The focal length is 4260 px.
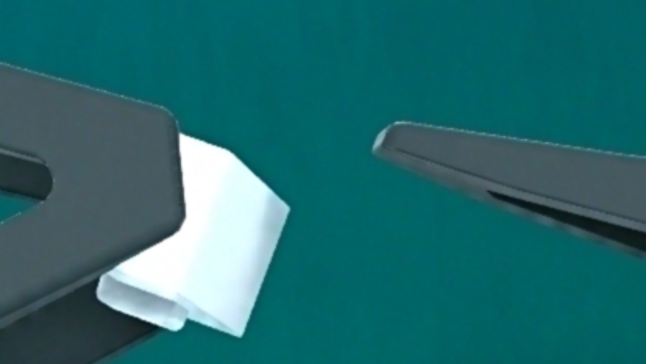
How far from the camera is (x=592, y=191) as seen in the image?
0.512 m

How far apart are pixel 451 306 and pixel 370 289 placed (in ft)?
0.054

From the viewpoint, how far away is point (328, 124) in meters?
0.831

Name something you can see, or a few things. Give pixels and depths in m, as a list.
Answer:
- white housing (219,211): 0.509 m

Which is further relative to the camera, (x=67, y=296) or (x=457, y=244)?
(x=457, y=244)

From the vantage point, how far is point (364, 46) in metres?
0.836

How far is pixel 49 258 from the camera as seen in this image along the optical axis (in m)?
0.499

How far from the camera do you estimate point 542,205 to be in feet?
1.751

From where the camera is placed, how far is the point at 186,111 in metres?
0.838

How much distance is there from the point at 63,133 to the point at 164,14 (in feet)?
1.132

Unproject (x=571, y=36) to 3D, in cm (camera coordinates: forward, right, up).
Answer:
(82.8, 4.8, 2.8)

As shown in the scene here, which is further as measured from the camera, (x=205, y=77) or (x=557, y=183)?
(x=205, y=77)

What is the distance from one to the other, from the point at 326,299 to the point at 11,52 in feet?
0.278

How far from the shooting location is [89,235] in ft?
1.640

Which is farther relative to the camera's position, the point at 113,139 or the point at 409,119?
the point at 409,119

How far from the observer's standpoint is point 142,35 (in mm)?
845

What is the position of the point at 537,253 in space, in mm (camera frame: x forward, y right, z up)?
(815, 41, -14)

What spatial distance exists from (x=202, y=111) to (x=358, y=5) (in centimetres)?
3.7
